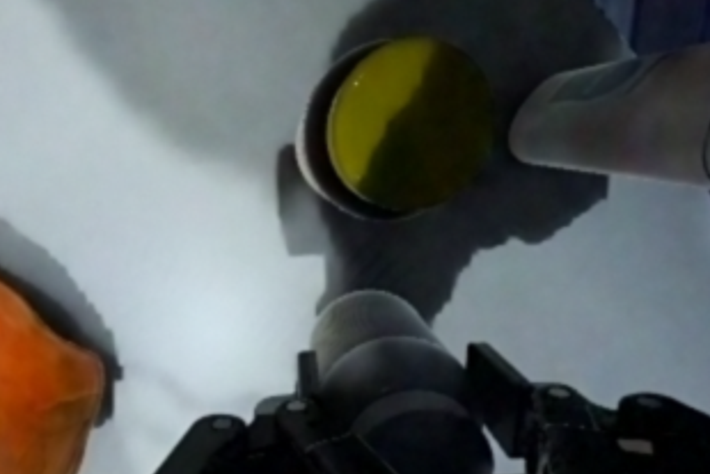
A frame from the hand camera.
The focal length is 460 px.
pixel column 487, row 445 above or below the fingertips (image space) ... below
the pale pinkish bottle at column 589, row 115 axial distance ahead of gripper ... 15mm
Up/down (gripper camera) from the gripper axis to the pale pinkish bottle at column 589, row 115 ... up
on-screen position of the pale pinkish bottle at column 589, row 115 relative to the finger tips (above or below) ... above
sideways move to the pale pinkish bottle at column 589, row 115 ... 66mm right
